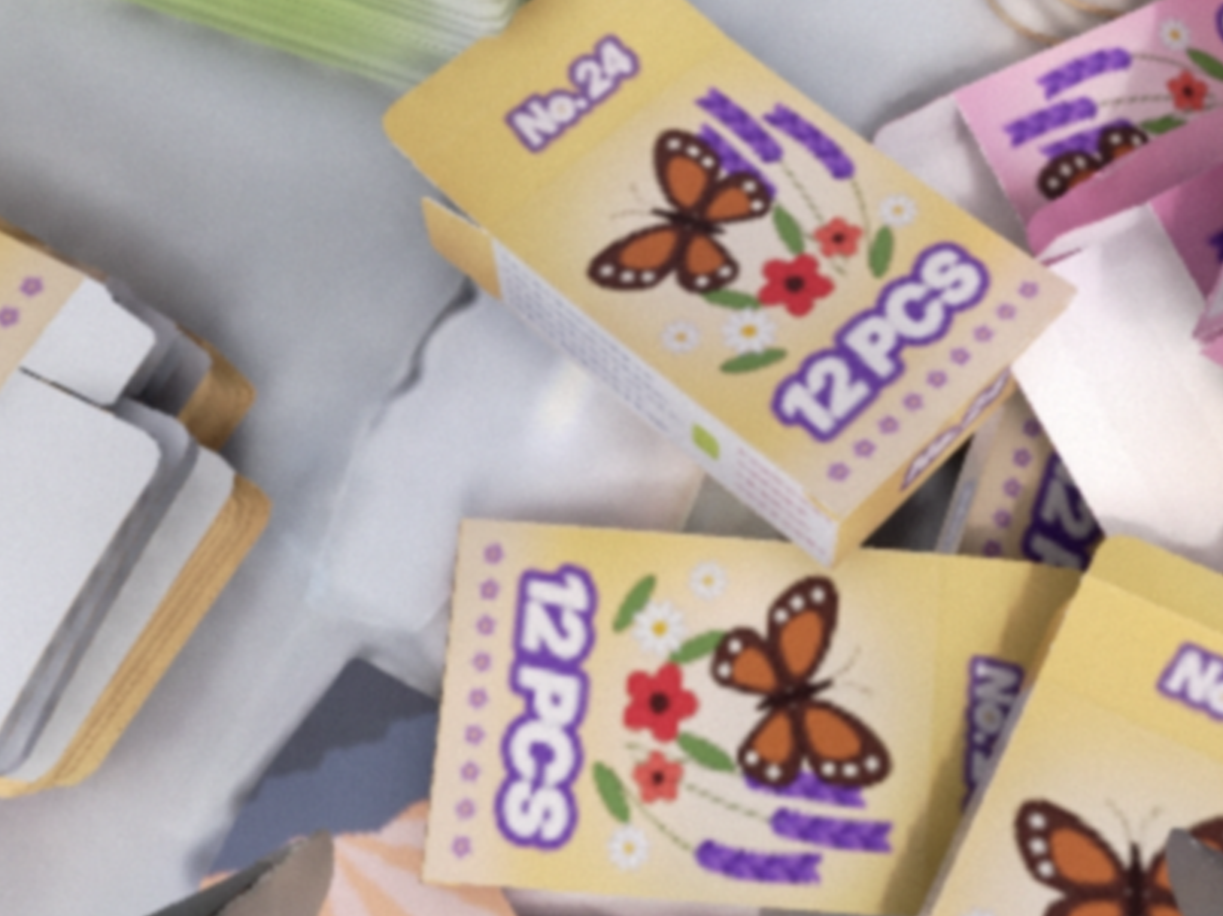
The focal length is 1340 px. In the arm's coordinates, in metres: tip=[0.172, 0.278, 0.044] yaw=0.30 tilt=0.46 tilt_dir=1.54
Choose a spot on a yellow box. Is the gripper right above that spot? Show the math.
Yellow box: pixel (763, 338)
Where the gripper would land: (658, 806)
Error right in the image ≈ 0.016 m
Error up in the image ≈ 0.083 m
Image right, in the arm's axes = (cos(yaw), sin(yaw)) = (cos(0.30), sin(0.30)) = (0.955, 0.296)
Image up, in the arm's axes = (-sin(yaw), cos(yaw)) = (-0.296, 0.955)
Move = error right × image right + error up × image up = 0.016 × (0.955, 0.296) + 0.083 × (-0.296, 0.955) = (-0.009, 0.084) m
Goal = tip + move = (0.172, 0.278) + (-0.009, 0.084) = (0.163, 0.362) m
Distance to move = √((-0.009)² + 0.084²) = 0.084 m
Lined up (within 0.02 m)? 0.084 ≥ 0.02, so no
